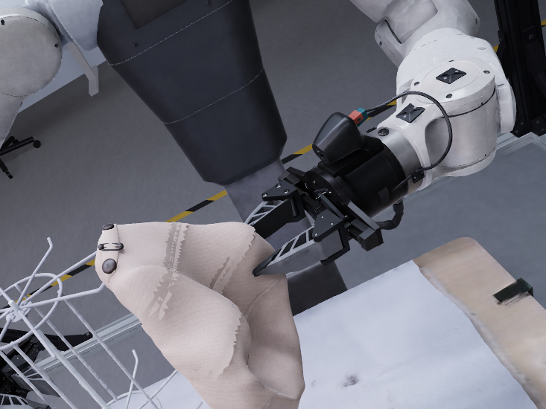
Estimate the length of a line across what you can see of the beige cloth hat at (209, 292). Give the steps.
Physical span ≈ 21.0 cm
Endpoints: (152, 222), (299, 400)
Apparent span = sqrt((299 - 152)^2 + (400 - 222)^2) = 231 px
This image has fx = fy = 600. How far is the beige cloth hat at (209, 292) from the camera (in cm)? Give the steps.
Distance = focal length * physical span / apparent span = 600 * 21.0 / 231 = 54.5 cm
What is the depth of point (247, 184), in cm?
96.3
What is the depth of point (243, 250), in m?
0.557
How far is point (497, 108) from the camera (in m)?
0.583
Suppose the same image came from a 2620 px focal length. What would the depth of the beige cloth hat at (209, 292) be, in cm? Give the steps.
Distance = focal length * physical span / apparent span = 2620 * 21.0 / 231 = 238.2 cm
